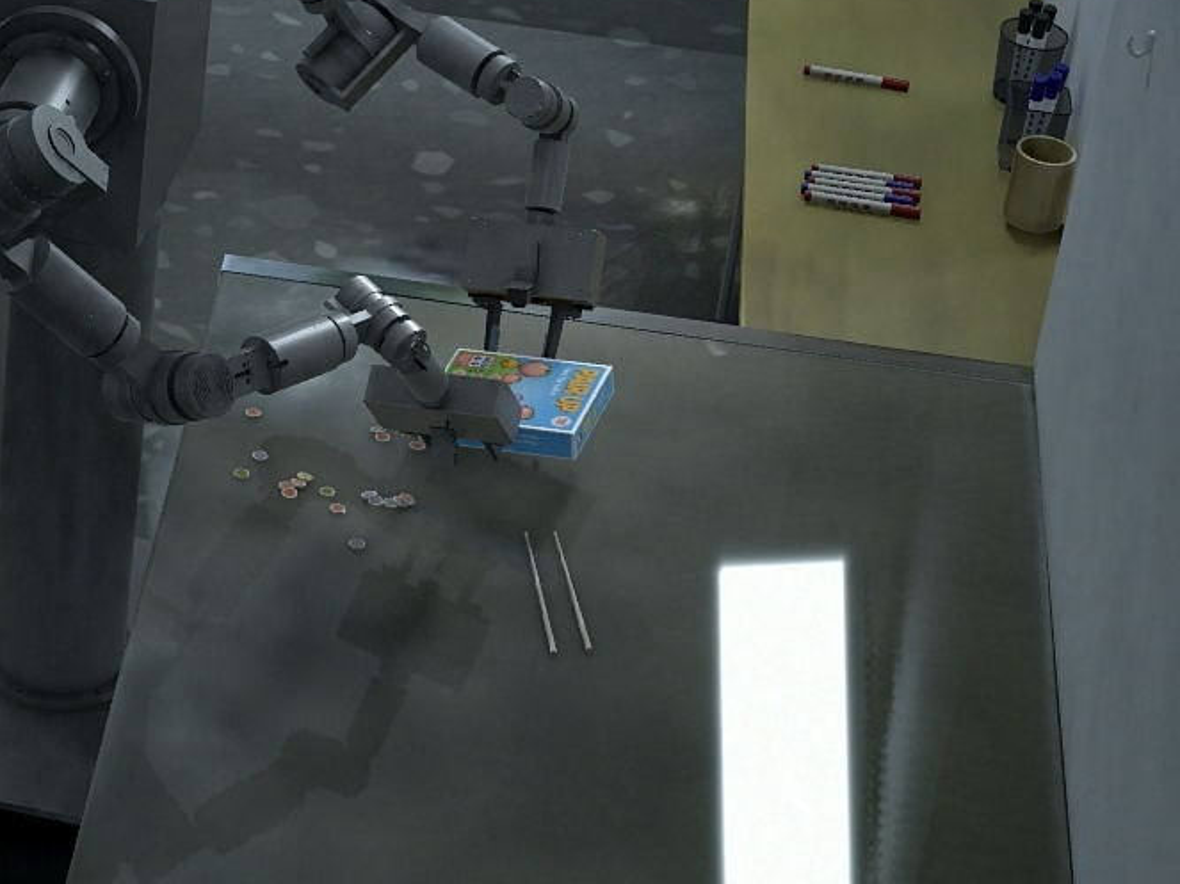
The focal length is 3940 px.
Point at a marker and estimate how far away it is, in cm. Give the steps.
Position in the image: (846, 200)
Endpoints: (804, 195), (920, 214)
Apparent span = √((920 - 804)² + (214 - 195)²) = 118 px
True span ≈ 15.0 cm
Distance from the camera = focal length · true span / apparent span = 3940 · 15.0 / 118 = 500.8 cm
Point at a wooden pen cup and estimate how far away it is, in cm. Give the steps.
Position in the image: (1054, 162)
Endpoints: (1028, 230), (1049, 137)
Apparent span = √((1049 - 1028)² + (230 - 137)²) = 95 px
True span ≈ 12.6 cm
Distance from the camera = focal length · true span / apparent span = 3940 · 12.6 / 95 = 522.6 cm
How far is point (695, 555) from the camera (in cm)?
433.4
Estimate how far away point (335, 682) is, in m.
4.063
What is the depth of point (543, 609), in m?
4.206
